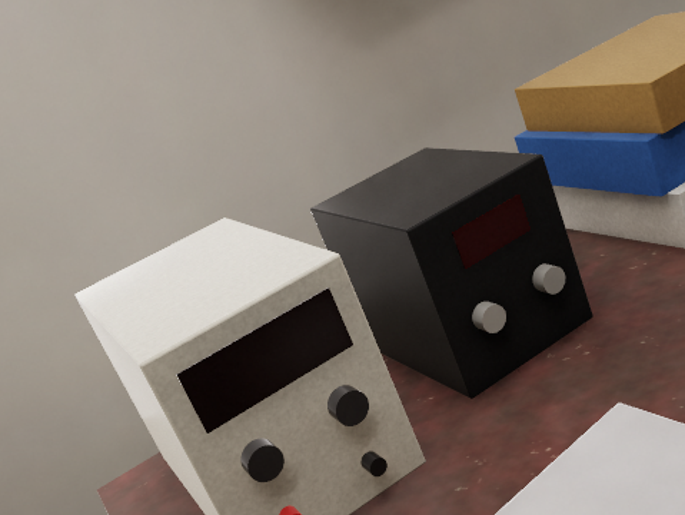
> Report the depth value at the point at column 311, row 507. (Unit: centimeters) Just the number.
52.0
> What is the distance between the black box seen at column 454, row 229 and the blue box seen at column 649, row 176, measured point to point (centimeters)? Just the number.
19.7
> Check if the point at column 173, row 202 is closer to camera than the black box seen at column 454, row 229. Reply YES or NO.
NO
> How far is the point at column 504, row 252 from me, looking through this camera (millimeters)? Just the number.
594
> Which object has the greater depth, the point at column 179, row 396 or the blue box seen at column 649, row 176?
blue box seen at column 649, row 176
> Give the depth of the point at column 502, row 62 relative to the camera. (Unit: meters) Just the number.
1.082
